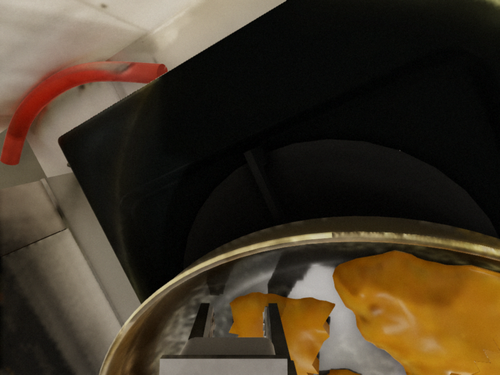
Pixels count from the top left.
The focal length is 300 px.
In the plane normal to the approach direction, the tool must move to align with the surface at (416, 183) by 3.8 in right and 2.5 in up.
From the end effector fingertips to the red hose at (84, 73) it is 9.9 in.
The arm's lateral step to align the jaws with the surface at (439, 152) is 4.3 in right.
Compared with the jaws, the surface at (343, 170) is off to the right.
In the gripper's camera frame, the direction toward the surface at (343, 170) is up.
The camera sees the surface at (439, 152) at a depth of 6.4 in.
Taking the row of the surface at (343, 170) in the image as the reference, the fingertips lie below it.
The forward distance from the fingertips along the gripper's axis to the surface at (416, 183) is 1.0 in.
